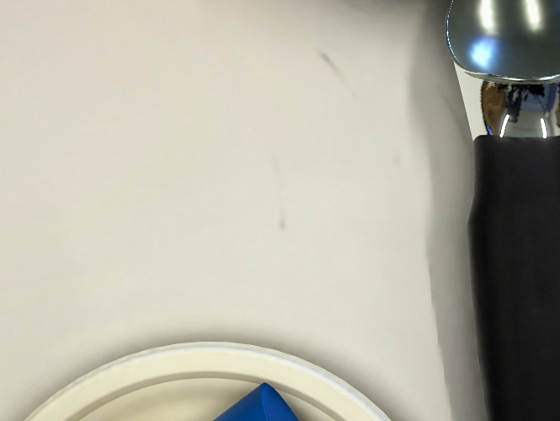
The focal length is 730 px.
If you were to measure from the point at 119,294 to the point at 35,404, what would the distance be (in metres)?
0.042

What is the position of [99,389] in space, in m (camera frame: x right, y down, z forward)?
(-0.052, 0.052, 0.218)

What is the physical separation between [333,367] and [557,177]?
0.297ft

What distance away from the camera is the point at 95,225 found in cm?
24.7

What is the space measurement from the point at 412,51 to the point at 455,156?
0.041 metres

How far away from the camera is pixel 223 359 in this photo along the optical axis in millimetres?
217

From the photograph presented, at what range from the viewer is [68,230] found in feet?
0.812

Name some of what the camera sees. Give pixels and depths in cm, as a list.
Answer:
- ice cream scoop (532,252): 20.9 cm

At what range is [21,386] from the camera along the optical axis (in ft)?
0.776

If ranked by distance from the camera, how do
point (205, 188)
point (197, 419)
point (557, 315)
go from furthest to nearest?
1. point (205, 188)
2. point (197, 419)
3. point (557, 315)

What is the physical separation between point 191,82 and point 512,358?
140 millimetres

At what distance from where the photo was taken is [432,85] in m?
0.252

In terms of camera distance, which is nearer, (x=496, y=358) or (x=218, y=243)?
(x=496, y=358)

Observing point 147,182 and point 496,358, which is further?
point 147,182

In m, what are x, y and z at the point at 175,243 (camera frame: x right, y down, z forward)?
(-0.034, 0.011, 0.244)

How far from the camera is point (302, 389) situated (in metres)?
0.214

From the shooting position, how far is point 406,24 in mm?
258

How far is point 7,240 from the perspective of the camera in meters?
0.248
